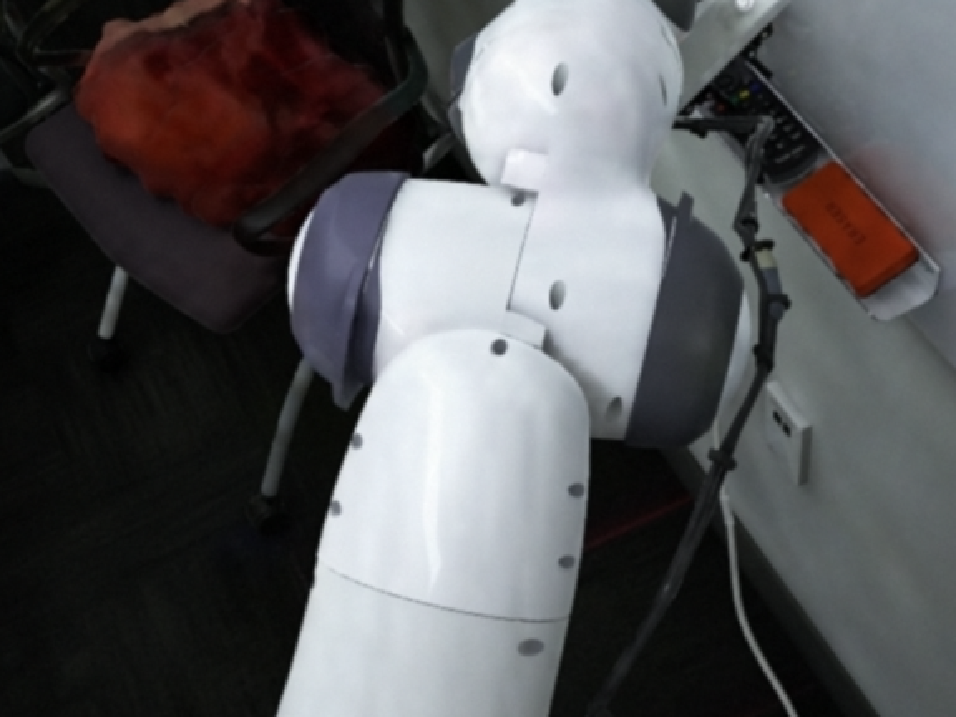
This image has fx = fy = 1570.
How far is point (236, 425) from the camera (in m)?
2.423
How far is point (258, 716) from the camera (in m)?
2.111
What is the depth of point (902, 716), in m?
1.782
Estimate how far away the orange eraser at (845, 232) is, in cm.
118.9
